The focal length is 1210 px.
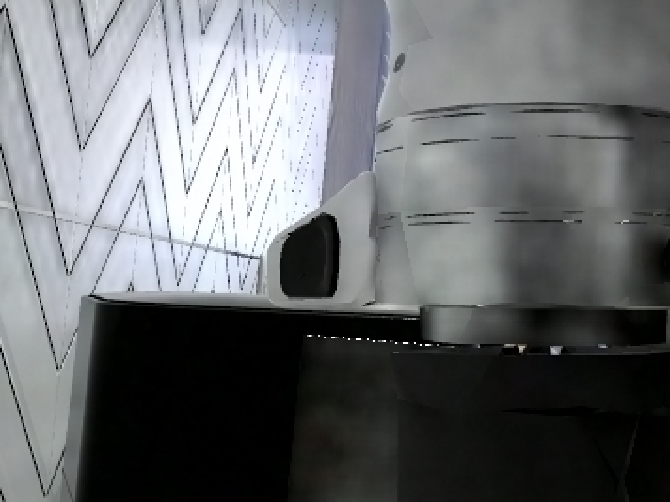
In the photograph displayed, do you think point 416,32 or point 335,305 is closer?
point 416,32

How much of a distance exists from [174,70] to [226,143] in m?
0.235

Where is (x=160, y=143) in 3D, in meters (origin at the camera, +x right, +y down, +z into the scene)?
(-0.146, -0.090, 1.019)

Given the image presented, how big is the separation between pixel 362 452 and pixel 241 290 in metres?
0.949

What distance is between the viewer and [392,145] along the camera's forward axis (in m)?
0.299

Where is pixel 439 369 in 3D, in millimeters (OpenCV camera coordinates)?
(25, 29, 292)

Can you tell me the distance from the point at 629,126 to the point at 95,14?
2.018 feet

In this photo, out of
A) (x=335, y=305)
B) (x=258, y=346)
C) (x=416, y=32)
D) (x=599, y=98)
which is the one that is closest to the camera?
(x=599, y=98)

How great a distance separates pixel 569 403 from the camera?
0.903 feet

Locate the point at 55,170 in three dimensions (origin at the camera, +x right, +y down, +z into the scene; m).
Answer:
(-0.179, -0.052, 0.780)

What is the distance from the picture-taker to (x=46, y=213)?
0.770 meters

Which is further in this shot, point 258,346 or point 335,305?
point 258,346

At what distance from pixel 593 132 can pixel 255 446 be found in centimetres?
23.8

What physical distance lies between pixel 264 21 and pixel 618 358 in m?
1.174

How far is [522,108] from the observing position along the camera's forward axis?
10.77 inches

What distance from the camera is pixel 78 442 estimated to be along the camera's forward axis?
488 millimetres

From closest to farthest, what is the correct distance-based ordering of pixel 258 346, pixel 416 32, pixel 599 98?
pixel 599 98 → pixel 416 32 → pixel 258 346

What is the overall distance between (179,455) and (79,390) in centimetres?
6.9

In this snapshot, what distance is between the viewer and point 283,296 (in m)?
0.353

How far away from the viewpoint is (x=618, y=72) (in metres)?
0.274

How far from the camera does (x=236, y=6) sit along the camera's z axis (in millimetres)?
1255

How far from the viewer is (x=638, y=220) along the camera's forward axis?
0.273m

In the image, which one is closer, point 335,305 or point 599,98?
point 599,98
